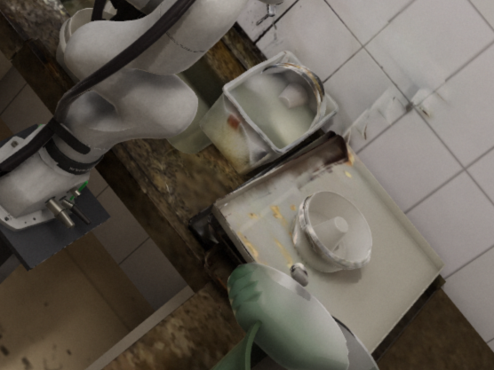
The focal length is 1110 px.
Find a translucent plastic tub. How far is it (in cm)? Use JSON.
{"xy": [258, 115], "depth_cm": 255.5}
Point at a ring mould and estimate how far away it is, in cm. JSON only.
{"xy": [338, 232], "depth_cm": 238.7}
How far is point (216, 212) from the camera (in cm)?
228.1
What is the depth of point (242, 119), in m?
2.482
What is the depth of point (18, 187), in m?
2.022
